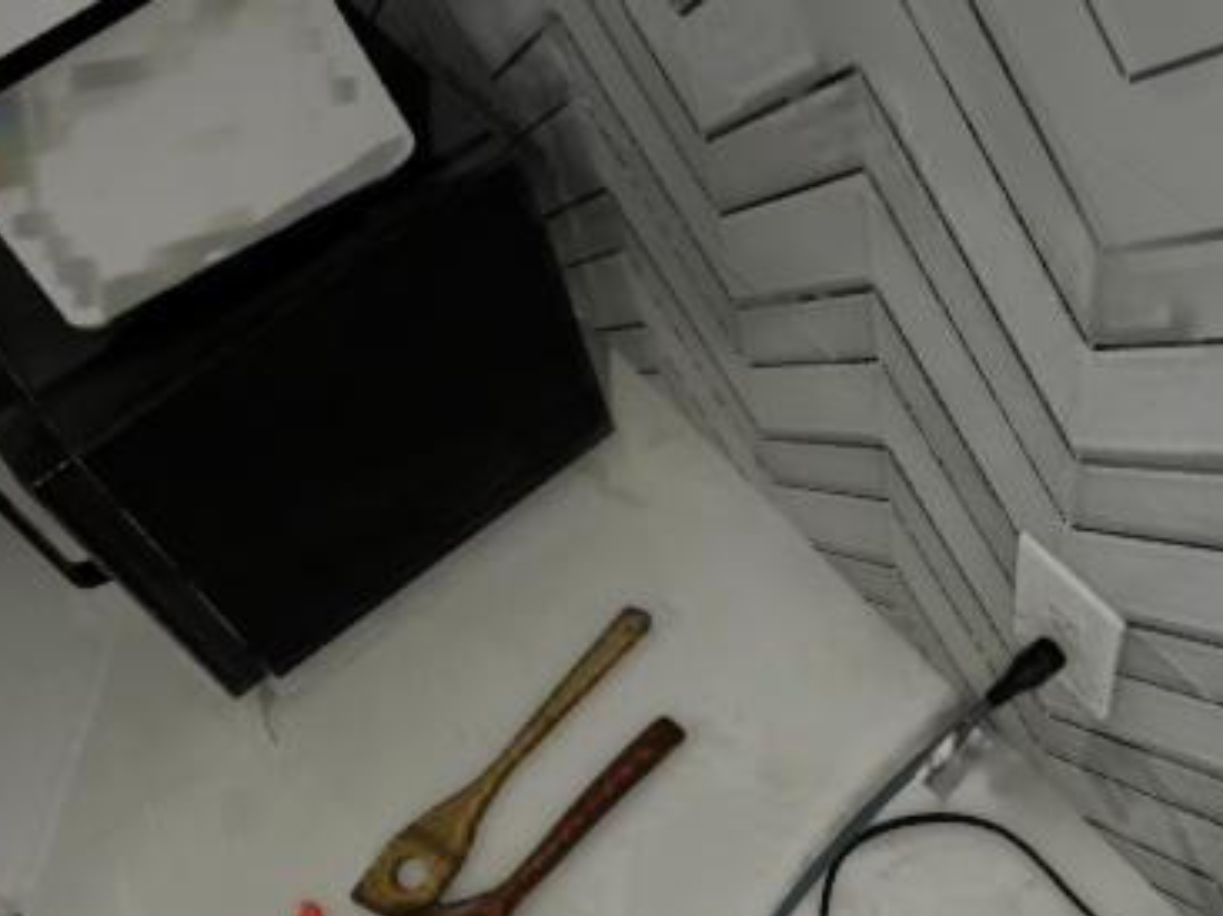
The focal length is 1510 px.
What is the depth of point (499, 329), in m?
1.068
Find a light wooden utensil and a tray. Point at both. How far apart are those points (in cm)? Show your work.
Light wooden utensil: at (422, 840), depth ≈ 109.8 cm
Tray: at (245, 152), depth ≈ 96.0 cm
Difference in the image plane ≈ 46.8 cm
Depth difference = 109.8 − 96.0 = 13.8 cm
Straight-line distance = √(difference in the image plane² + depth difference²) = √(46.8² + 13.8²) = 48.8 cm
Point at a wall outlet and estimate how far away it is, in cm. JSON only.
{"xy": [1050, 593], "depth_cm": 83.4}
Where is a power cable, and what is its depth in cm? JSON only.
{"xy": [943, 770], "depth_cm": 86.9}
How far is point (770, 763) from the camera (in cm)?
110.3
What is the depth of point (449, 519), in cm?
117.4
